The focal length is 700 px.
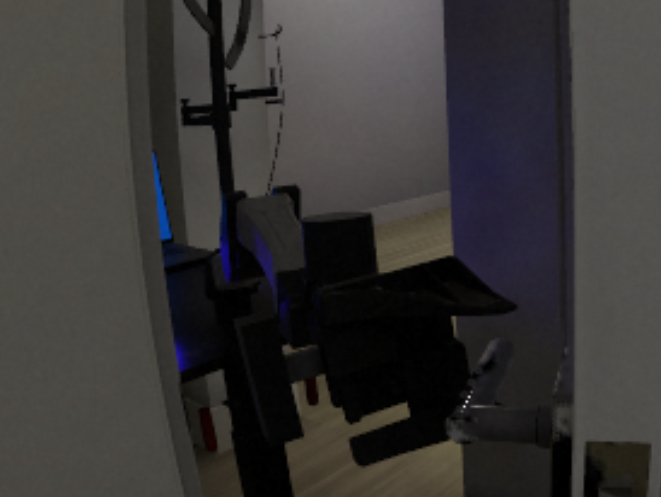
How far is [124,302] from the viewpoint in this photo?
1.080 ft

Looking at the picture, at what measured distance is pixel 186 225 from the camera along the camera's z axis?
2100mm

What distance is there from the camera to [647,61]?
0.205 m

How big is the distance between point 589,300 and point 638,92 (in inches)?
2.90

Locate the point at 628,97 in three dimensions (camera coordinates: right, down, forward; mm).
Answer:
(96, -50, 210)

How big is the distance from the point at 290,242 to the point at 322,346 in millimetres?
246

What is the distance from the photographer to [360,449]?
1.503ft

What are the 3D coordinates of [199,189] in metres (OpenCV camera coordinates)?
(-0.405, -0.176, 2.120)

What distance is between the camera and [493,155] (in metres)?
1.323

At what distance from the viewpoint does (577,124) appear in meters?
0.219

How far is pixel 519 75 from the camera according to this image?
1.248m

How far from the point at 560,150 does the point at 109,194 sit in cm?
81.3

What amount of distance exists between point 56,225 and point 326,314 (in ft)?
0.633

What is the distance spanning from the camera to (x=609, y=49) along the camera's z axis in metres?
0.209

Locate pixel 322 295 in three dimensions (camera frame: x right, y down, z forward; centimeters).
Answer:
(-0.5, 2.9, 44.0)

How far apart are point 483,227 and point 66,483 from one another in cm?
115.8

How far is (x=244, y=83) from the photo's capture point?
2.202 meters
